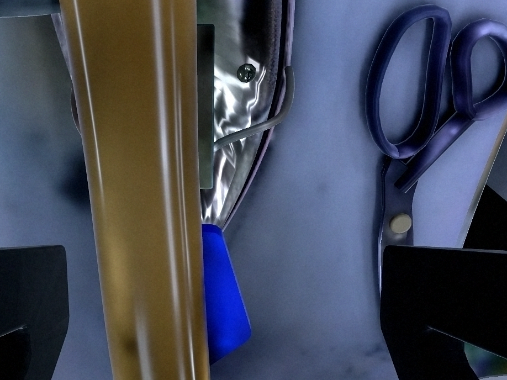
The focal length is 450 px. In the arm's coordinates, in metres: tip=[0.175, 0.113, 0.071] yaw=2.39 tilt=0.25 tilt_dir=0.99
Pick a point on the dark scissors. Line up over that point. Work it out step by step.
Dark scissors: pixel (399, 204)
Where the gripper would land: (212, 129)
Offset right in the image ≈ 0.105 m
Offset up in the image ≈ -0.082 m
Image right, in the arm's axes = (cos(yaw), sin(yaw)) = (cos(2.39), sin(2.39)) = (-0.731, 0.683)
Image up, in the arm's axes = (-sin(yaw), cos(yaw)) = (-0.683, -0.731)
Move = offset right × image right + offset up × image up = 0.105 × (-0.731, 0.683) + (-0.082) × (-0.683, -0.731) = (-0.021, 0.132) m
New position = tip + move = (0.175, 0.113) + (-0.021, 0.132) = (0.154, 0.245) m
Length of the move = √((-0.021)² + 0.132²) = 0.134 m
Lined up already (within 0.02 m)? 0.134 ≥ 0.02, so no
